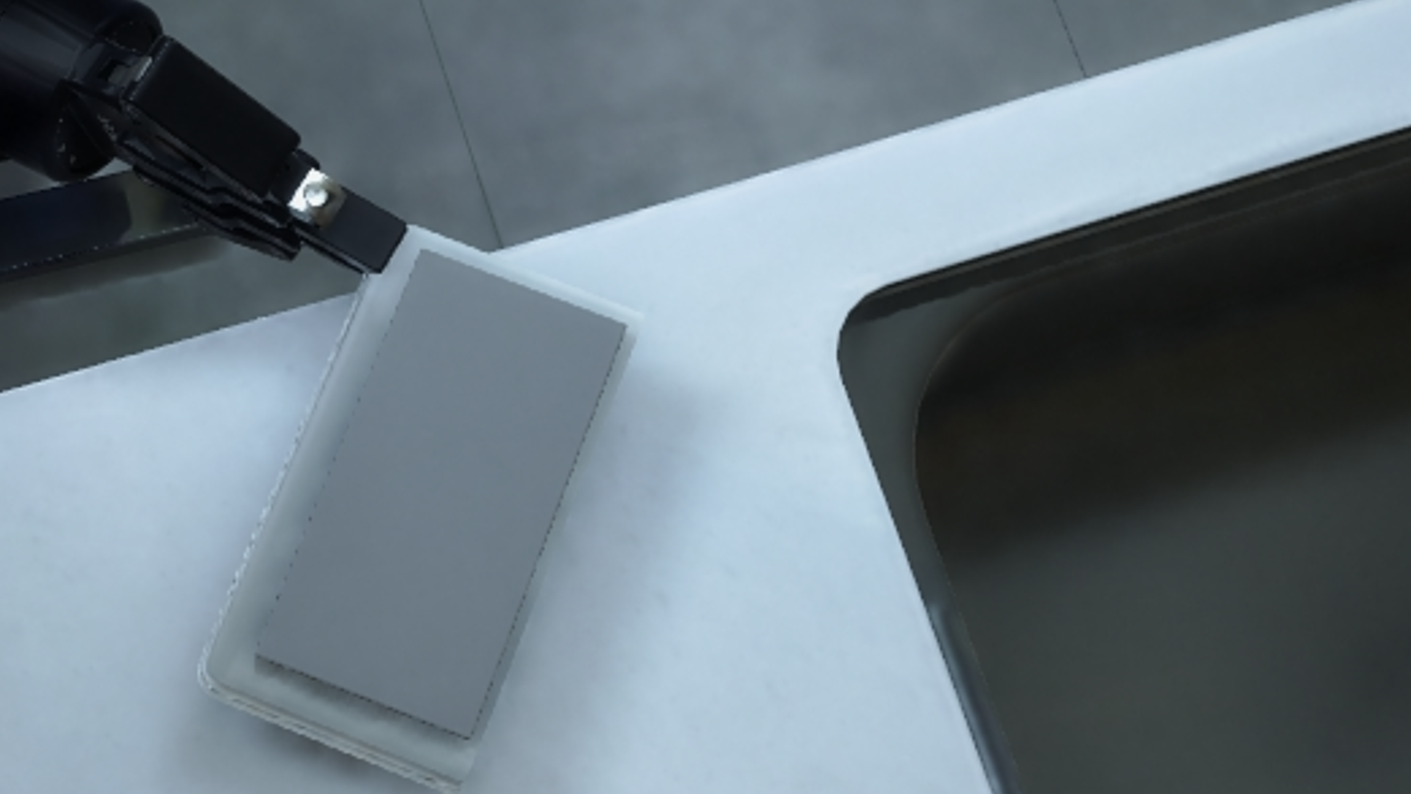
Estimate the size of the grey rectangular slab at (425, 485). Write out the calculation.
True size ≈ 17.5 cm
Endpoints: (323, 742), (514, 266)
Size in the image = √((514 − 323)² + (742 − 266)²) = 513 px
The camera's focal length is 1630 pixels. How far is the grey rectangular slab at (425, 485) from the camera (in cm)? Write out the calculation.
Depth = focal length × true size ÷ size in the image = 1630 × 17.5 ÷ 513 = 55.6 cm
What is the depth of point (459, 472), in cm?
55.2
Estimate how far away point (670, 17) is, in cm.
157.2
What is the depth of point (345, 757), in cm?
58.9
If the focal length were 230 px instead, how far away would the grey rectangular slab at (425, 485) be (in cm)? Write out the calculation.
Depth = focal length × true size ÷ size in the image = 230 × 17.5 ÷ 513 = 7.8 cm
